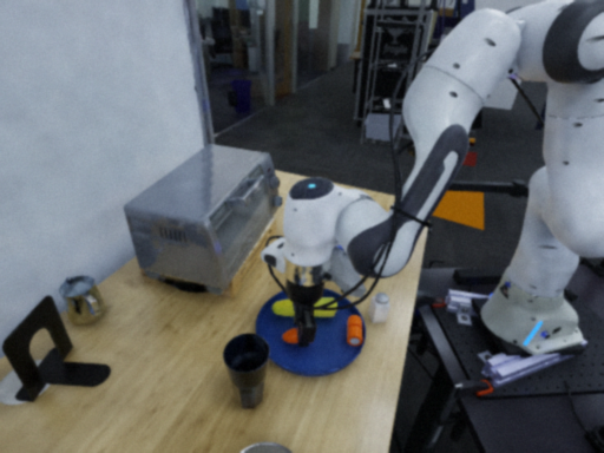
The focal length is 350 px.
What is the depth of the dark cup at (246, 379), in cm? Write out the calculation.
True size ~ 13.9 cm
Edge pixels: (246, 334), (246, 409)
Size in pixels = 409 - 334 = 75 px
Distance = focal length * true size / size in pixels = 350 * 13.9 / 75 = 64.9 cm
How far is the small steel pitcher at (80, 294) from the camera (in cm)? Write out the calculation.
True size ~ 11.1 cm
Edge pixels: (74, 276), (91, 323)
Size in pixels = sqrt((91 - 74)**2 + (323 - 276)**2) = 50 px
Distance = focal length * true size / size in pixels = 350 * 11.1 / 50 = 77.7 cm
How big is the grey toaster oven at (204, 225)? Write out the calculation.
True size ~ 42.8 cm
Edge pixels: (143, 270), (275, 175)
Size in pixels = sqrt((275 - 143)**2 + (270 - 175)**2) = 163 px
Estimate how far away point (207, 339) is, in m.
0.759
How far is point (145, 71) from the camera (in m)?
0.959
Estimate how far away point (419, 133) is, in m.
0.512
